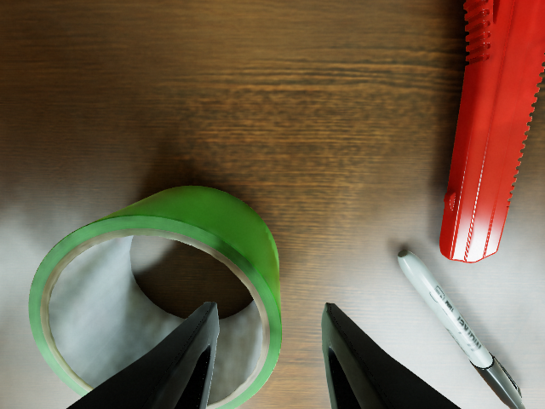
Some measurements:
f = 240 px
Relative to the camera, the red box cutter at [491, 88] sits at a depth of 9.6 centimetres.
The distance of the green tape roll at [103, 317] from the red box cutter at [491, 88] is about 19.4 centimetres.
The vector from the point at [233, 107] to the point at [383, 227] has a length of 9.8 centimetres.
